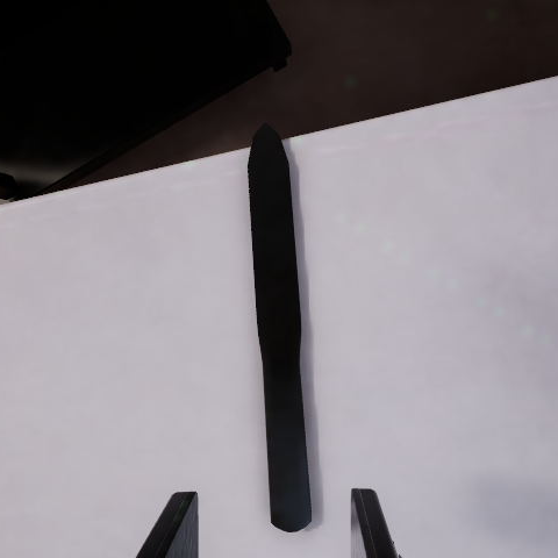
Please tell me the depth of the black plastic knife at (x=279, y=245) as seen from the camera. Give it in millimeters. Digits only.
190
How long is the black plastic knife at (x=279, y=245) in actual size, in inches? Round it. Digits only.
6
